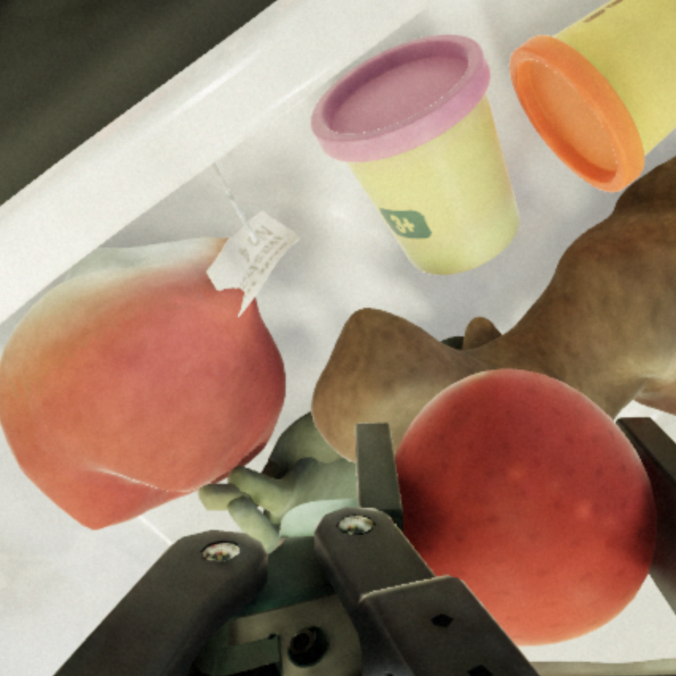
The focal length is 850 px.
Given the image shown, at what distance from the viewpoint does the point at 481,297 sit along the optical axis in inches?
11.91

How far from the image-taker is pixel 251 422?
9.63 inches

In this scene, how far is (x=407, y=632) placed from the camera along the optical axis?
93 mm

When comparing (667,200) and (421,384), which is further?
(667,200)

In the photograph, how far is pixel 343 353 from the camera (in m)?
0.238

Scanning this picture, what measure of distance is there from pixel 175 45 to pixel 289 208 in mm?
61

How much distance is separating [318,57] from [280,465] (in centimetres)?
14.9

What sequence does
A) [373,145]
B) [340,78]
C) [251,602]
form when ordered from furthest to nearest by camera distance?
[340,78] > [373,145] > [251,602]

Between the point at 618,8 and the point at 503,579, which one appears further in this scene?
the point at 618,8

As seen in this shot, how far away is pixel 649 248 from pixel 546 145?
53mm

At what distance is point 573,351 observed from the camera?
0.247 meters

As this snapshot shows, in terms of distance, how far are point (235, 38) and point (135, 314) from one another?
8.8 centimetres

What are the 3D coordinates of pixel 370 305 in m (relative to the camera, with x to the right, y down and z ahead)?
(0.011, -0.011, 0.295)

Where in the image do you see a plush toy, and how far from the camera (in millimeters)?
[111, 411], 212 millimeters

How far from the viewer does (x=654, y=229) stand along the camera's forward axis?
25.2 centimetres

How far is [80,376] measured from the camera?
214mm

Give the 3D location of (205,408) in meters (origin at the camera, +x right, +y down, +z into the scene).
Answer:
(-0.035, 0.018, 0.227)

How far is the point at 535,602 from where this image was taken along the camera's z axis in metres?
0.134
